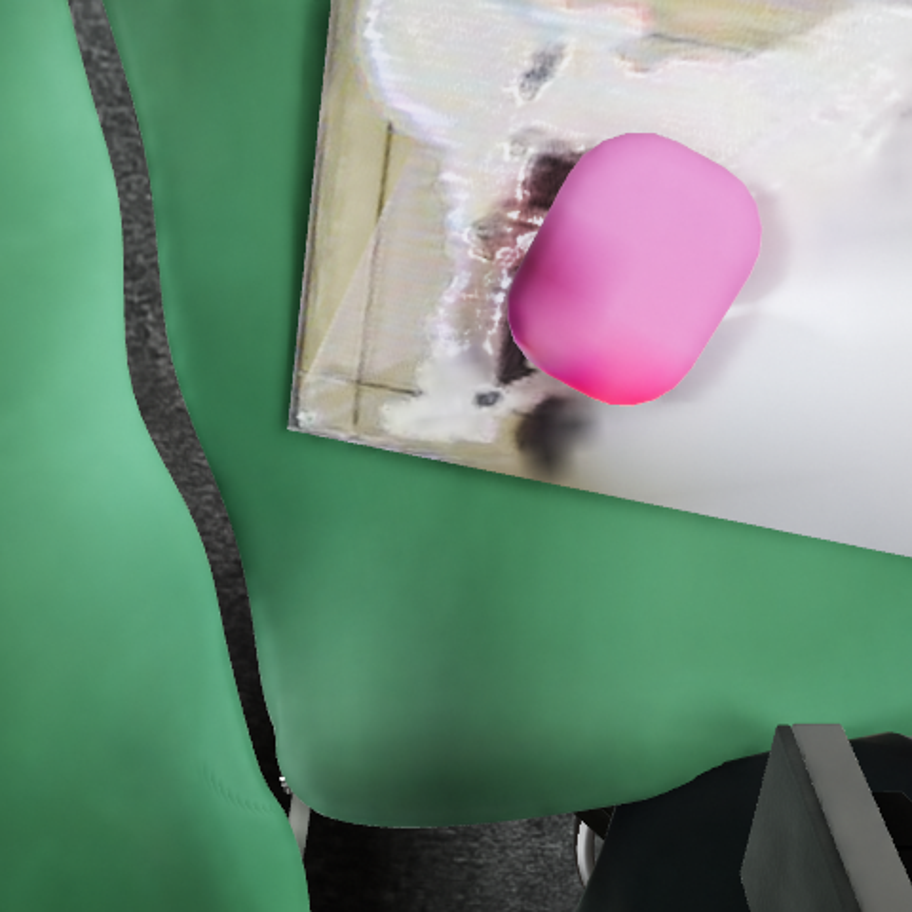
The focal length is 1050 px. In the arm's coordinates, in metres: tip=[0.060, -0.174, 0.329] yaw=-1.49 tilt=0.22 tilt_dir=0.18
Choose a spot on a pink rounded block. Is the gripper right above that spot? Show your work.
Pink rounded block: at (607, 310)
Where the gripper would land: (430, 256)
Gap right in the image: about 0.068 m
Gap up in the image: about -0.014 m
Image right, in the arm's axes = (cos(yaw), sin(yaw)) = (cos(-1.49), sin(-1.49)) = (0.081, -0.997)
Image up, in the arm's axes = (-sin(yaw), cos(yaw)) = (0.997, 0.081)
Move = gap right * image right + gap up * image up = 0.068 * (0.081, -0.997) + (-0.014) * (0.997, 0.081) = (-0.008, -0.069) m
Target = tip + move = (0.060, -0.174) + (-0.008, -0.069) = (0.052, -0.243) m
Distance to move = sqrt((-0.008)^2 + (-0.069)^2) = 0.069 m
Lined up (within 0.02 m)? 0.069 >= 0.02, so no
